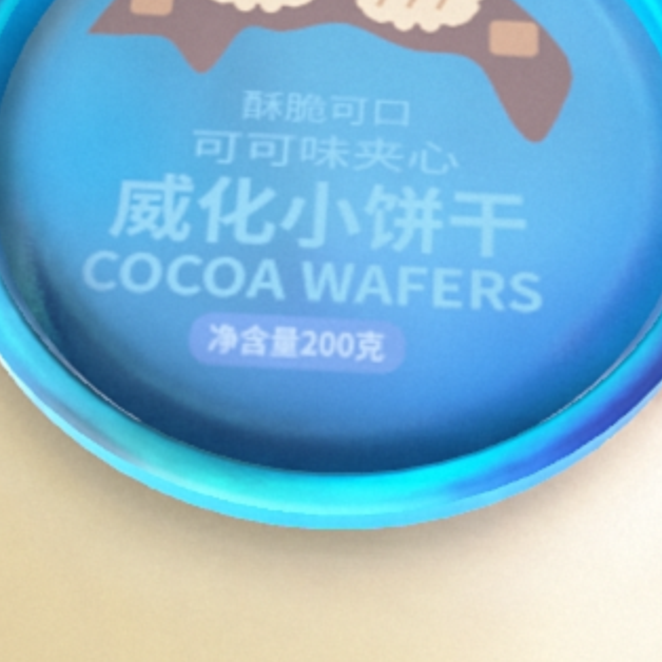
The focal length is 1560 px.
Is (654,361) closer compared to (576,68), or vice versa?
(654,361)

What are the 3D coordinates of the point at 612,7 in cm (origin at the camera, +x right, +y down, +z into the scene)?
(4.3, -5.0, 23.7)

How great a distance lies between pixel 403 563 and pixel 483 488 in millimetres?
18

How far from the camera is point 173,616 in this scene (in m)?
0.206

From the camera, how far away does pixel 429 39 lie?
0.235 m

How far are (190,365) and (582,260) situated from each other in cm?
5.7

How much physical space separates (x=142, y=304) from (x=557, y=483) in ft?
0.205

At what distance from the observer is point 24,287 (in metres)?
0.218

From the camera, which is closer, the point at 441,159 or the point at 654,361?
the point at 654,361

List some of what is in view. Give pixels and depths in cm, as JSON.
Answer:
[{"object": "blue round lid", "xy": [310, 108], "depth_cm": 23.0}]

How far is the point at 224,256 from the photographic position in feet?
0.721

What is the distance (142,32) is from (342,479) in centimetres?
7.9

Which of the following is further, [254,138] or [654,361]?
[254,138]

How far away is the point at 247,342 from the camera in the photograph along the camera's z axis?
21.4 cm

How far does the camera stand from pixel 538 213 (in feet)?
0.730

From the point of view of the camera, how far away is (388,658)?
0.204 m

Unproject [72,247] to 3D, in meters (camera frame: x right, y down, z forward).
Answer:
(-0.036, -0.012, 0.220)

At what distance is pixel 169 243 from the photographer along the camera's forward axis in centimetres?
22.1
